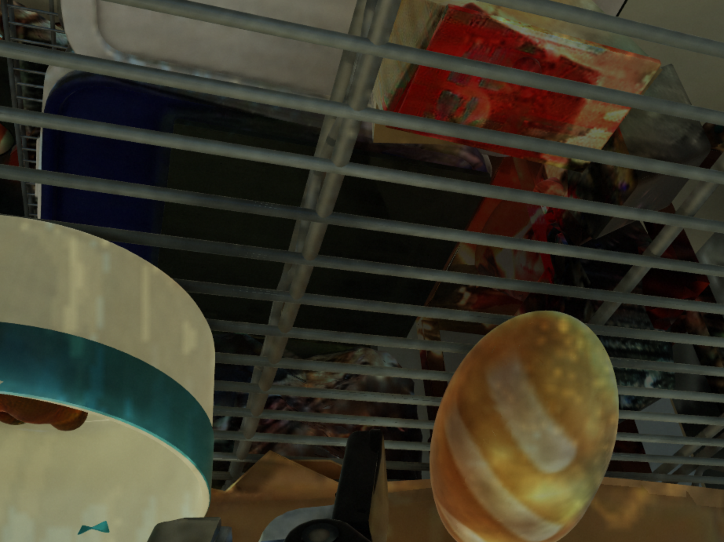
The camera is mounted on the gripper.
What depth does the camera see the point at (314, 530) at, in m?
About 0.114 m.

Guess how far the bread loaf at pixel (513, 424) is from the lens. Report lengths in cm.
Depth: 21.6 cm.

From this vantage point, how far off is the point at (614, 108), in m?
Somewhere near 0.465 m.

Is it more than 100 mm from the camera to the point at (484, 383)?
yes

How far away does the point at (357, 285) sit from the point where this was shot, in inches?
Depth: 33.0 in.

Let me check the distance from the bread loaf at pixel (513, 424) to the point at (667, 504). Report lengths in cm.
Estimated: 19.1 cm.

